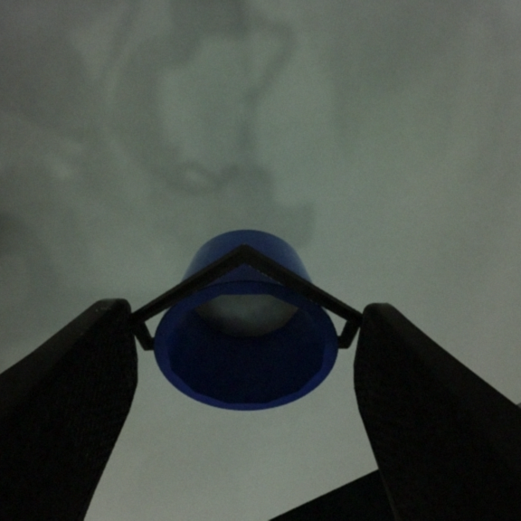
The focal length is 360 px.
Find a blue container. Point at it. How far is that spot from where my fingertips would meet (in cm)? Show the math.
Where the fingertips would meet: pixel (245, 332), depth ≈ 8.3 cm
Blue container: pixel (252, 355), depth ≈ 10.7 cm
Ahead = object depth - fingertip depth = 10.7 - 8.3 = 2.4 cm
Right of the fingertips ≈ 0.2 cm
Down from the fingertips ≈ 1.2 cm
Total distance = √(ahead² + right² + down²) = √(2.4² + 0.2² + 1.2²) = 2.7 cm
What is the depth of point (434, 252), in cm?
21.0
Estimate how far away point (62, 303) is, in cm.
15.0
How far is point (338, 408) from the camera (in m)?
0.250
